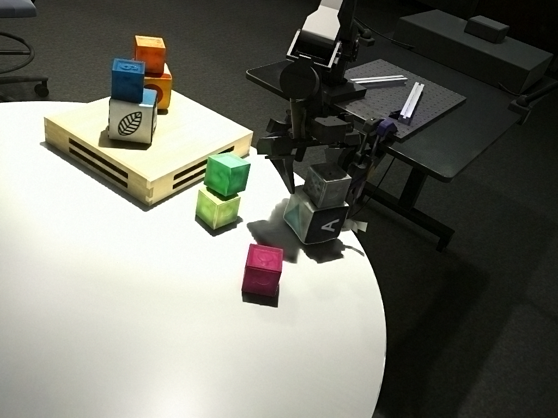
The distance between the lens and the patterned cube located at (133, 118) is 95.0 cm.
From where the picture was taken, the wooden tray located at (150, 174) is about 91.4 cm away.
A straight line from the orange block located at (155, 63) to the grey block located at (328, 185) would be 45.4 cm long.
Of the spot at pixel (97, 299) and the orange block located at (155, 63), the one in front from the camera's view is the spot at pixel (97, 299).
